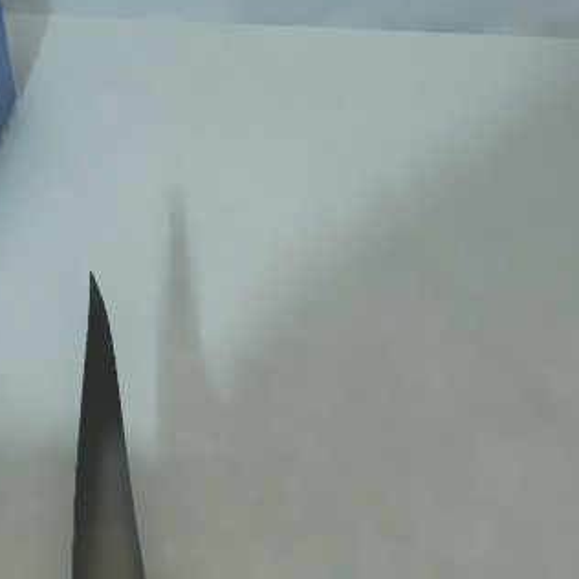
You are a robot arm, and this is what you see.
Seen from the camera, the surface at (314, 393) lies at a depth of 24 cm.
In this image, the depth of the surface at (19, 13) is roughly 32 cm.
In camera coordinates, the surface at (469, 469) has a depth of 23 cm.
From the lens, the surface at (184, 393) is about 24 cm away.
